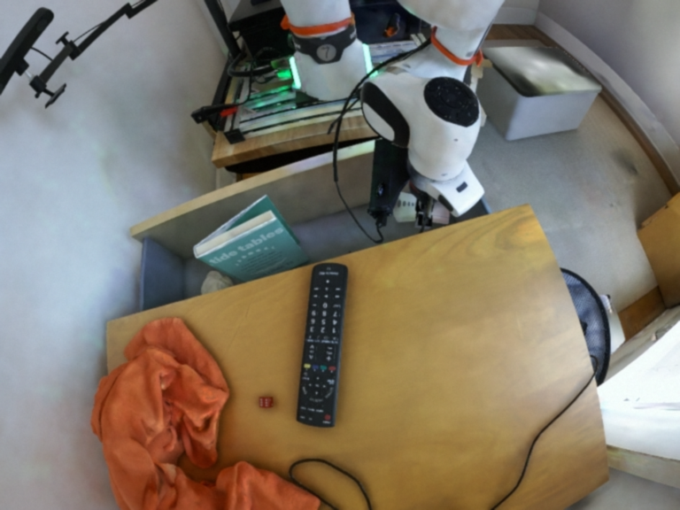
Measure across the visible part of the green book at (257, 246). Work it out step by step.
True size: about 16.5 cm
Edge pixels: (223, 272), (288, 225)
Size in the image = sqrt((288 - 223)^2 + (272 - 225)^2) = 80 px
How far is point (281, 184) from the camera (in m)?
0.576
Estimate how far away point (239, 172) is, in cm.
64.9
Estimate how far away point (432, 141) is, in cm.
31.9
